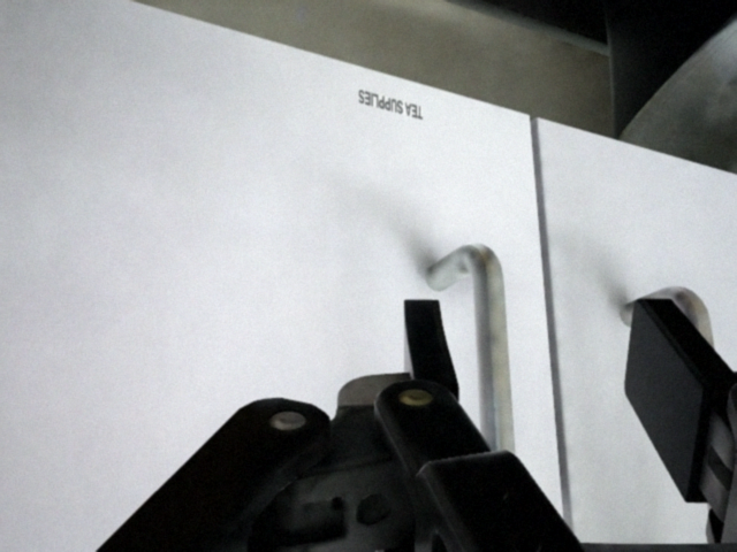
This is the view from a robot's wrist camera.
Comparing pixel [221, 261] and pixel [346, 92], the more distant object is pixel [346, 92].
Comparing pixel [325, 539] and pixel [591, 326], the more distant object is pixel [591, 326].
Comparing pixel [526, 508] and pixel [585, 461], the more distant object is pixel [585, 461].
The scene depth at pixel [114, 92] is 25.0 centimeters.
The Euclidean distance from pixel [591, 326] to pixel [346, 92] measures 12.1 centimeters.
